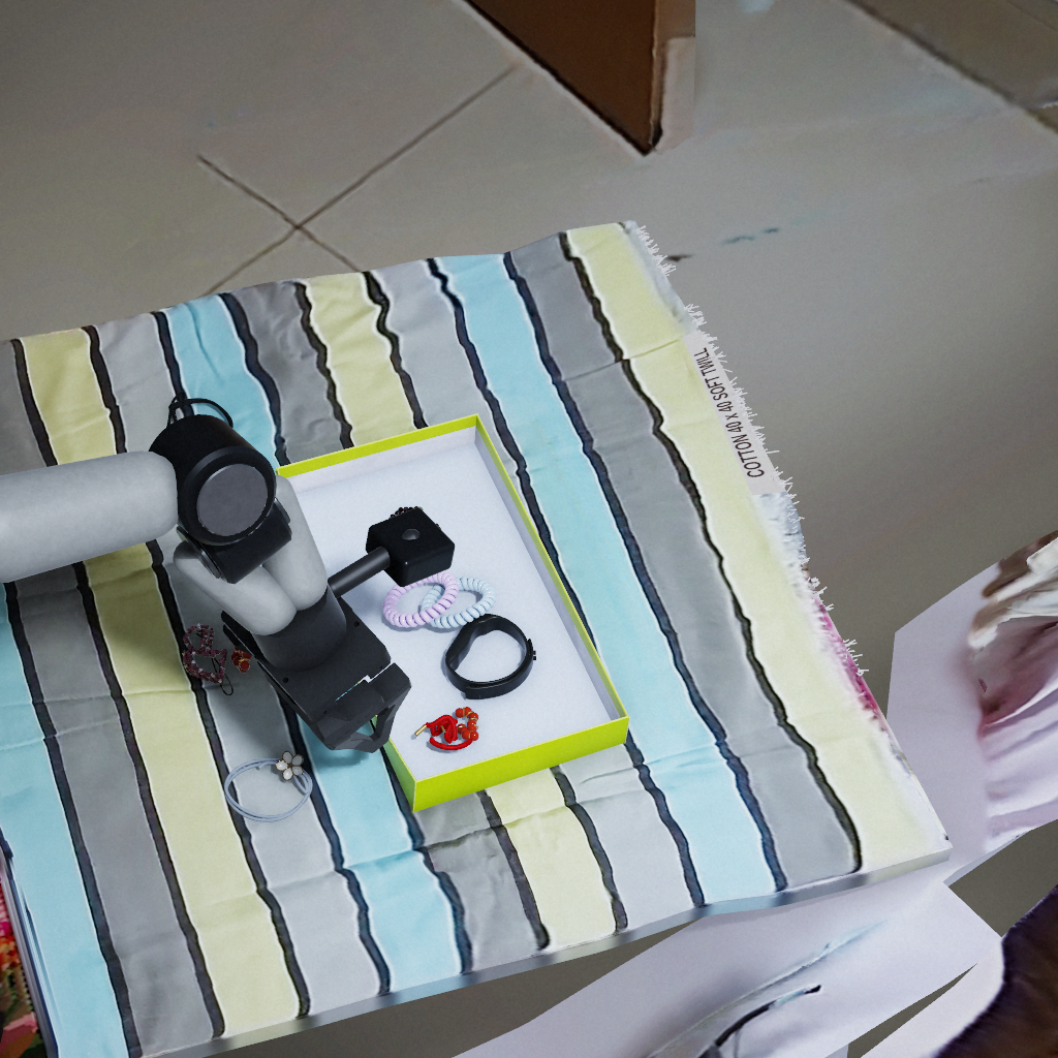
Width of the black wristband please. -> Best guess: 0.06 m.
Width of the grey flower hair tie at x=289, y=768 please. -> Best guess: 0.06 m.
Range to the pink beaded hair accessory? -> It's 2.41 m away.
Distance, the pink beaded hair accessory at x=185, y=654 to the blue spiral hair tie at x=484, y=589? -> Best guess: 0.21 m.
